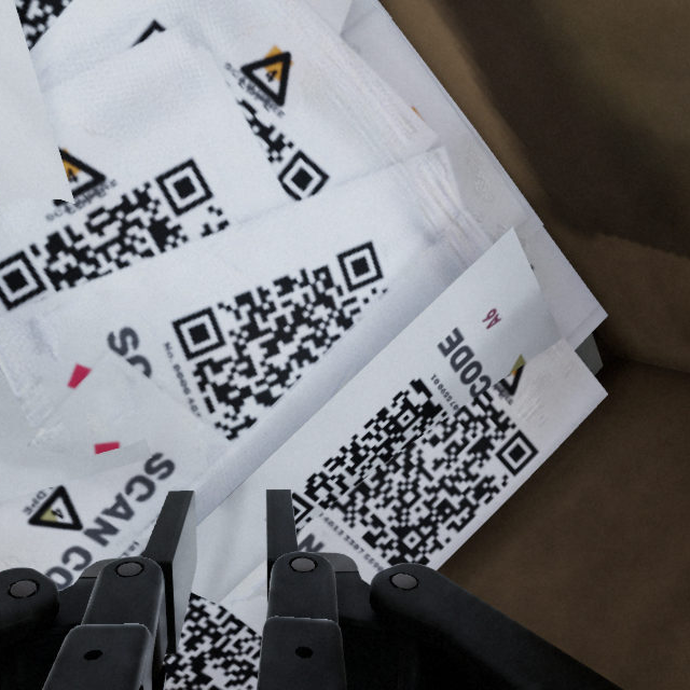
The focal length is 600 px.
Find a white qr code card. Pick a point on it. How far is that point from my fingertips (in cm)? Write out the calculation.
Where the fingertips would meet: pixel (231, 525), depth ≈ 16.0 cm
White qr code card: pixel (457, 341), depth ≈ 18.9 cm
Forward = object depth − fingertip depth = 18.9 − 16.0 = 2.9 cm
Right of the fingertips ≈ 6.9 cm
Down from the fingertips ≈ -4.9 cm
Distance = √(forward² + right² + down²) = √(2.9² + 6.9² + (-4.9)²) = 8.9 cm
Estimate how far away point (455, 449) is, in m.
0.208
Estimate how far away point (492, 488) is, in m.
0.215
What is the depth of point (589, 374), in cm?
21.6
